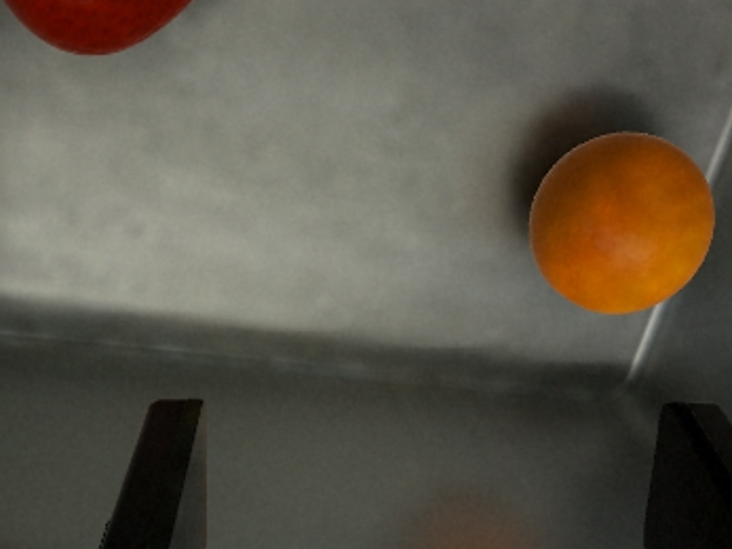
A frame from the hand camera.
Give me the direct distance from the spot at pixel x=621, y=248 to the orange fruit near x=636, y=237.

0.4 cm

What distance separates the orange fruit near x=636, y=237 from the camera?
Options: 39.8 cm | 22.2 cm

22.2 cm

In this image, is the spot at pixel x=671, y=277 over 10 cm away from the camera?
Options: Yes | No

Yes

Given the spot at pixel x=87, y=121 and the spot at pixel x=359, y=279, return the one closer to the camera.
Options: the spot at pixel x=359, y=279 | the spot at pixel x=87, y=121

the spot at pixel x=87, y=121

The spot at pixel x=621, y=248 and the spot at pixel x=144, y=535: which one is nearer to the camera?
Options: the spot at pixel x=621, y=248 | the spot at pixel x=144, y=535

the spot at pixel x=144, y=535

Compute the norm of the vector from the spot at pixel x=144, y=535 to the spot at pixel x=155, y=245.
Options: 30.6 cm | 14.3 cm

14.3 cm

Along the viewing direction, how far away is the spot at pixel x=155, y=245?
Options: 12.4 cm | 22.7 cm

22.7 cm

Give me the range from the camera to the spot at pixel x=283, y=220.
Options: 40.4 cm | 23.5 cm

23.5 cm

